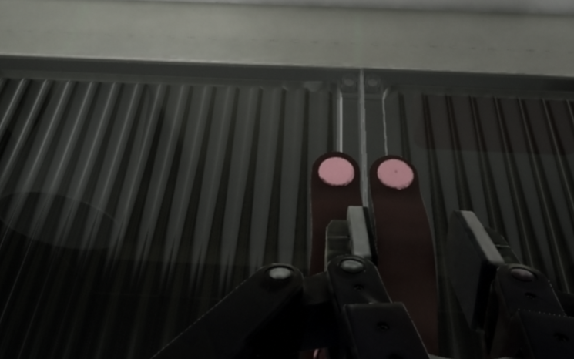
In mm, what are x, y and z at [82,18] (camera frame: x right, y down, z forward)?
(-109, -87, 262)

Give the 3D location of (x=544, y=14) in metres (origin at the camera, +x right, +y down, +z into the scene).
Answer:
(0.138, -0.089, 0.262)

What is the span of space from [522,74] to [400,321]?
0.19m

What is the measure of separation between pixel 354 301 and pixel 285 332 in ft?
0.07

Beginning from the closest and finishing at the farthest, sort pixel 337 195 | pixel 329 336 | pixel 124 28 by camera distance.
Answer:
1. pixel 329 336
2. pixel 337 195
3. pixel 124 28

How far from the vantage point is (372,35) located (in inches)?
9.99

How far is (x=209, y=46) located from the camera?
250 mm

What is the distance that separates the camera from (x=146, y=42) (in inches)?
9.91

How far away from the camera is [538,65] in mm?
241

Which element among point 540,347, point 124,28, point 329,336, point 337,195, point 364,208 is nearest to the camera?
point 540,347

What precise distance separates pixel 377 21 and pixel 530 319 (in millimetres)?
197

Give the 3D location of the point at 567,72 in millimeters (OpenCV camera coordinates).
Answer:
(137, -52, 238)

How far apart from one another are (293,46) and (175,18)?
67 millimetres

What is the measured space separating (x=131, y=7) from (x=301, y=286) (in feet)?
0.69

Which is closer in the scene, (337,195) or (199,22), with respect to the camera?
(337,195)

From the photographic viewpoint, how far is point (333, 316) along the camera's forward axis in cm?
12.0

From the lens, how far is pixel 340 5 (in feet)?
0.87

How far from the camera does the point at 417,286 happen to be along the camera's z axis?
16.8cm

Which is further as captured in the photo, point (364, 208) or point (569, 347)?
point (364, 208)

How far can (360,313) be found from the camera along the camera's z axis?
0.319 feet

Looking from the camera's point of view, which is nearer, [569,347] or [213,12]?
[569,347]

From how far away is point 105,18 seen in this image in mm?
262

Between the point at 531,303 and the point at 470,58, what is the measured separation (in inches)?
6.50
